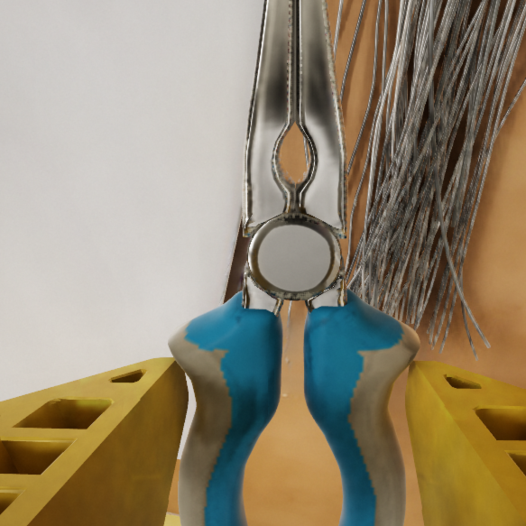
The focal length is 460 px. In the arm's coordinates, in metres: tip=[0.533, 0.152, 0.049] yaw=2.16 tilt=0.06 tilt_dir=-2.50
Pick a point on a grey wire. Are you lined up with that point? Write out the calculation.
Grey wire: pixel (477, 98)
Where the gripper would land: (299, 262)
Offset right in the picture ≈ 0.044 m
Offset up in the picture ≈ 0.050 m
Picture right, in the arm's axes = (cos(yaw), sin(yaw)) = (cos(2.16), sin(2.16)) = (-0.556, 0.831)
Picture up, in the arm's axes = (-sin(yaw), cos(yaw)) = (-0.831, -0.556)
Move = offset right × picture right + offset up × picture up = 0.044 × (-0.556, 0.831) + 0.050 × (-0.831, -0.556) = (-0.066, 0.009) m
New position = tip + move = (0.533, 0.152) + (-0.066, 0.009) = (0.467, 0.161) m
Distance to move = √((-0.066)² + 0.009²) = 0.067 m
Lined up (within 0.02 m)? 0.067 ≥ 0.02, so no
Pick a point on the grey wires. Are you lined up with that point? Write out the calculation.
Grey wires: pixel (436, 173)
Where the gripper would land: (299, 262)
Offset right in the picture ≈ 0.036 m
Offset up in the picture ≈ 0.031 m
Picture right, in the arm's axes = (cos(yaw), sin(yaw)) = (cos(2.16), sin(2.16)) = (-0.556, 0.831)
Picture up, in the arm's axes = (-sin(yaw), cos(yaw)) = (-0.831, -0.556)
Move = offset right × picture right + offset up × picture up = 0.036 × (-0.556, 0.831) + 0.031 × (-0.831, -0.556) = (-0.046, 0.013) m
New position = tip + move = (0.533, 0.152) + (-0.046, 0.013) = (0.487, 0.165) m
Distance to move = √((-0.046)² + 0.013²) = 0.048 m
Lined up (within 0.02 m)? 0.048 ≥ 0.02, so no
